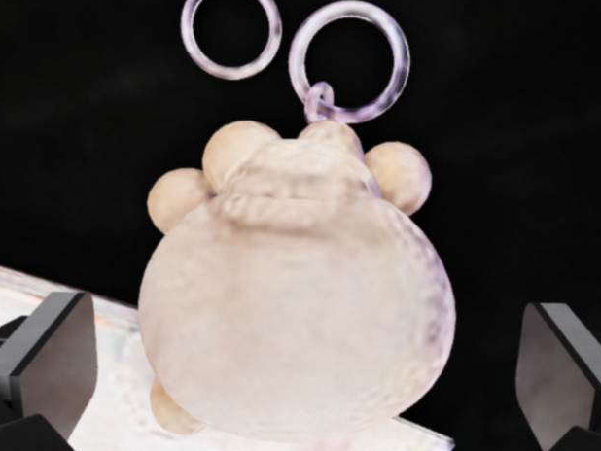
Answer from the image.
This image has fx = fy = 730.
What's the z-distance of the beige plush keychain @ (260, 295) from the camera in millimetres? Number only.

142

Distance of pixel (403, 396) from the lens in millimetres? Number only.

155

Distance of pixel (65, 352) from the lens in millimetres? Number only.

129

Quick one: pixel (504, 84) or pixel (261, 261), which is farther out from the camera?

pixel (504, 84)

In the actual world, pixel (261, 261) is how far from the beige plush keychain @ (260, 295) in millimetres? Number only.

7

